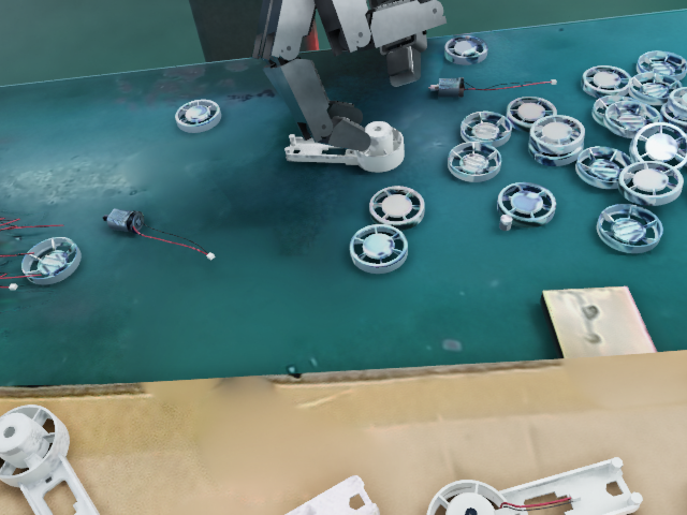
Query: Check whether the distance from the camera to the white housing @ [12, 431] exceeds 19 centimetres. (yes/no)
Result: Yes
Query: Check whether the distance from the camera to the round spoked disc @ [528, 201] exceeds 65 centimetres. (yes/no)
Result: No
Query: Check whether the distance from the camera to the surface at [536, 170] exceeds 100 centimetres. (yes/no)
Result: No
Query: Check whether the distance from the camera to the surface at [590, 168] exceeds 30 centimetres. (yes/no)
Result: Yes
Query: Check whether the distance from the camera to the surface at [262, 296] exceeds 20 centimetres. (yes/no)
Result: Yes
